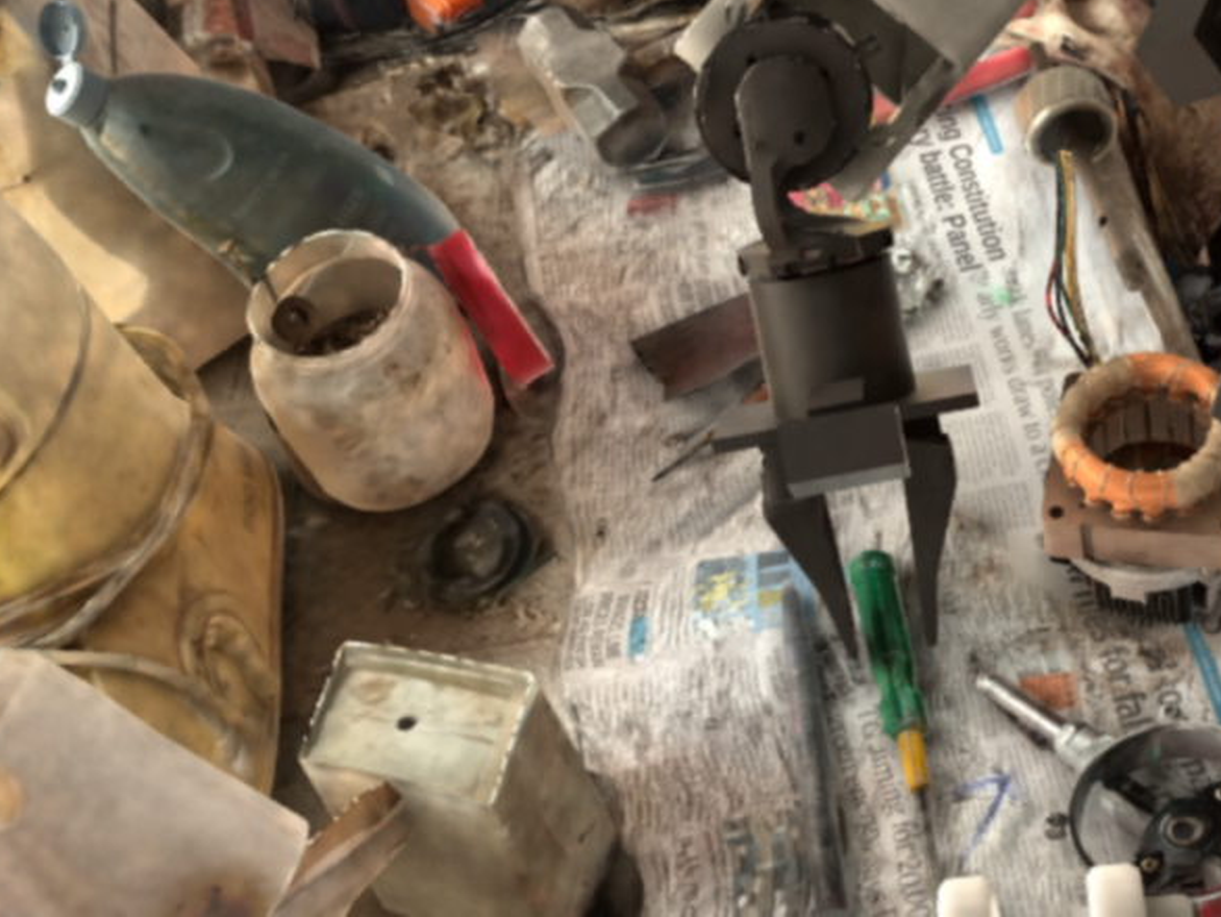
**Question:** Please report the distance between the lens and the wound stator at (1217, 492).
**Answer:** 0.833 m

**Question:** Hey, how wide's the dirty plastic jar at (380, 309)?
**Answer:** 0.093 m

